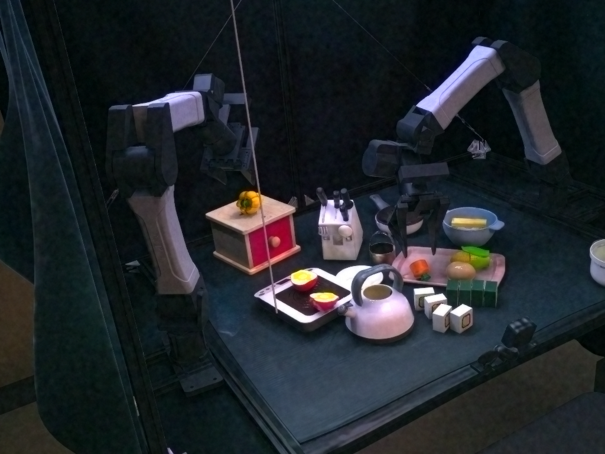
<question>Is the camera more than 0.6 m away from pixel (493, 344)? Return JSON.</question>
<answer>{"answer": true}</answer>
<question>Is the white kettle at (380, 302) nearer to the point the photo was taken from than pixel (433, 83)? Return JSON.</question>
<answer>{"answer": true}</answer>
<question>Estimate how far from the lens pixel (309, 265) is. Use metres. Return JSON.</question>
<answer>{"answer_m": 1.47}</answer>
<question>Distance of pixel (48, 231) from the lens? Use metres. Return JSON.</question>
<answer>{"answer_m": 0.57}</answer>
